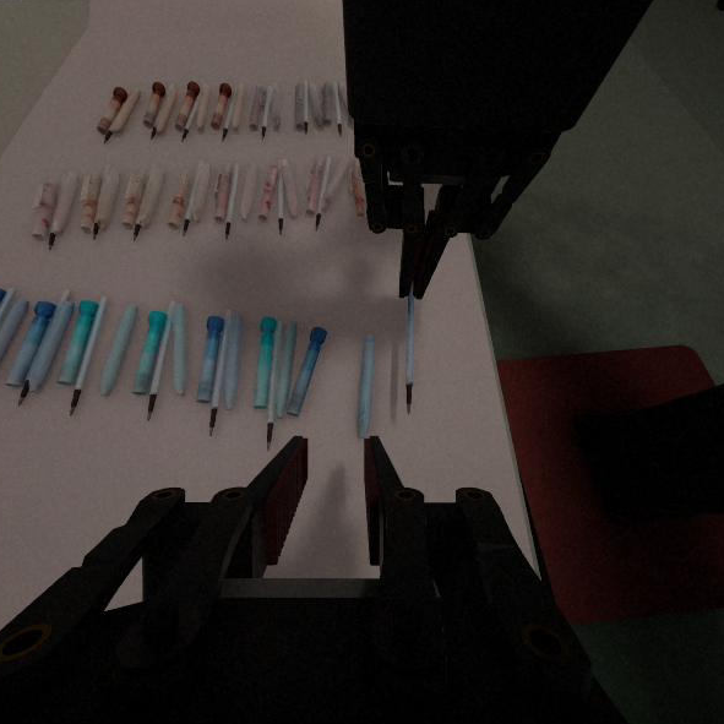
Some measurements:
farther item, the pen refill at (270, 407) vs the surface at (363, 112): The pen refill at (270, 407).
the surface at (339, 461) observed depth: 24 centimeters.
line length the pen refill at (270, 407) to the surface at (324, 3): 67 centimeters.
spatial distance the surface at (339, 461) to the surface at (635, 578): 66 centimeters.
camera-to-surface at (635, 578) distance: 58 centimeters.
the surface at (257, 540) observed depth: 9 centimeters.
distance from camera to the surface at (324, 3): 51 centimeters.
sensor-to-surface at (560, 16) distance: 10 centimeters.
